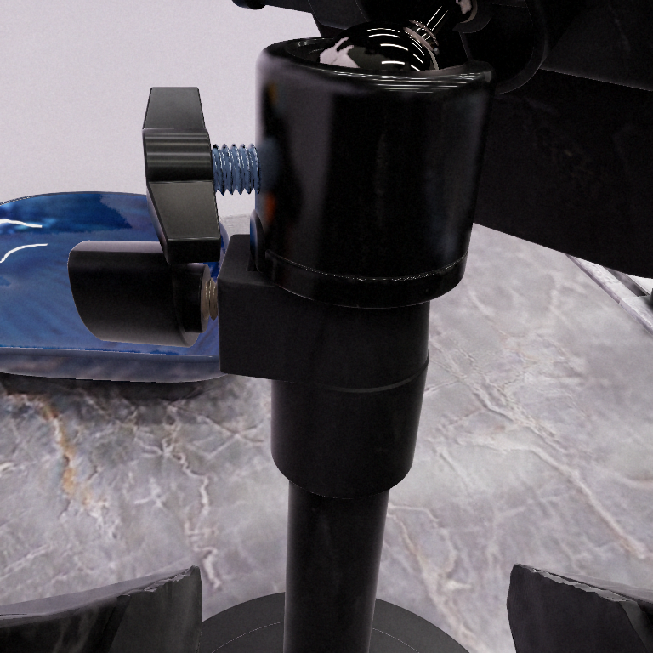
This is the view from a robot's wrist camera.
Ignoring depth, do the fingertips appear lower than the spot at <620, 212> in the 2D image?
Yes.

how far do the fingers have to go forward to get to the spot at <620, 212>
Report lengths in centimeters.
3.4 cm.

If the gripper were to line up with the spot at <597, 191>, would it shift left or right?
Right.

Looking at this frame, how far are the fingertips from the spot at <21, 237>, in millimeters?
342 mm.

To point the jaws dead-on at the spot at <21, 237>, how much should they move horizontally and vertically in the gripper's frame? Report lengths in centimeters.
Left 17.7 cm; down 4.9 cm.

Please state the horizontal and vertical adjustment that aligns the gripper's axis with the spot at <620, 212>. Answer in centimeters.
Right 4.9 cm; up 5.0 cm.

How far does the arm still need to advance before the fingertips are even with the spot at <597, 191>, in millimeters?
35 mm.

